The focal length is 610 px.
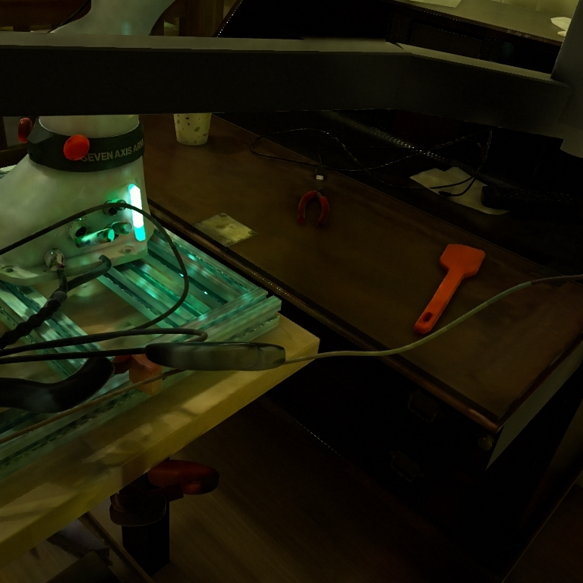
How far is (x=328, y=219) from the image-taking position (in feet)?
3.161

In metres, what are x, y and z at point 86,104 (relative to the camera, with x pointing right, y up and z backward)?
(-0.061, 0.056, -0.182)

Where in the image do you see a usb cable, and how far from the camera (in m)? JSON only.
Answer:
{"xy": [320, 172], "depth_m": 1.084}

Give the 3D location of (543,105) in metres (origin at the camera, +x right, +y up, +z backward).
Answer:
(0.095, 0.071, -0.232)

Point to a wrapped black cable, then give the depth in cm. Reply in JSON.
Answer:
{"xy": [55, 304], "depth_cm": 64.0}

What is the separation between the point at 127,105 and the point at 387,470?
4.037 feet

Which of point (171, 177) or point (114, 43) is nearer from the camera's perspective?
point (114, 43)

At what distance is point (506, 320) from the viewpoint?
2.573ft

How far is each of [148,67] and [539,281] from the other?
398 millimetres

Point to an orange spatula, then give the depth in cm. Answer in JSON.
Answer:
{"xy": [459, 259], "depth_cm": 87.6}

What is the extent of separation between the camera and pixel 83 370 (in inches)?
20.82

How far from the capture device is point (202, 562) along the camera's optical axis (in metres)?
1.322

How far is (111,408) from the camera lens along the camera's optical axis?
0.581 meters

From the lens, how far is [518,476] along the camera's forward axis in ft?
3.502

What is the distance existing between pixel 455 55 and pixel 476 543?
116.8 cm

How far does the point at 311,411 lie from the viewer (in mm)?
1424

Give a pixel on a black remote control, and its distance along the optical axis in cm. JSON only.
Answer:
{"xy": [505, 197], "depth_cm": 103.6}

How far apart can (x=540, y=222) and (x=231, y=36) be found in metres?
0.803

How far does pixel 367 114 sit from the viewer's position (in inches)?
54.78

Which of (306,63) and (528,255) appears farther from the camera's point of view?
(528,255)

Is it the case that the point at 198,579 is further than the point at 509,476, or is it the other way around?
the point at 198,579
